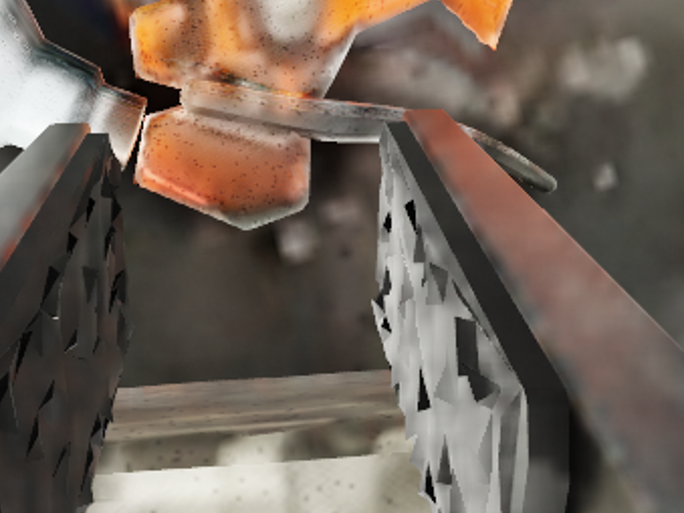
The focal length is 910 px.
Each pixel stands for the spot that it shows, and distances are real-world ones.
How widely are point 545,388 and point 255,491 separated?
0.072m

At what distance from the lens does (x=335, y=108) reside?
0.192 meters

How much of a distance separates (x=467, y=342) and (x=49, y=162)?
0.134 ft

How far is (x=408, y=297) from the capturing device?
0.074m

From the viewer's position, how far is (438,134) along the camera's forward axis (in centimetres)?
8.1

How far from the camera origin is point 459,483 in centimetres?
5.6

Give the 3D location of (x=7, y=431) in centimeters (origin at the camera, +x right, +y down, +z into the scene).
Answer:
(-1.8, 0.9, 4.7)

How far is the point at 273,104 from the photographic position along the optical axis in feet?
0.617

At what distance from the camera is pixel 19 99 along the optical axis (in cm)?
18.0

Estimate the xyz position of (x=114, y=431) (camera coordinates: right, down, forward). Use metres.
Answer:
(-0.031, 0.024, 0.119)

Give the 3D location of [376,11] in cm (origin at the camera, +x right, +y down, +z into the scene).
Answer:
(0.7, -5.3, 19.9)

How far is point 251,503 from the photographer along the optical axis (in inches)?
4.27

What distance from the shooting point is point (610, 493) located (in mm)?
38

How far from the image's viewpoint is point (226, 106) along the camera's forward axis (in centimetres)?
18.6
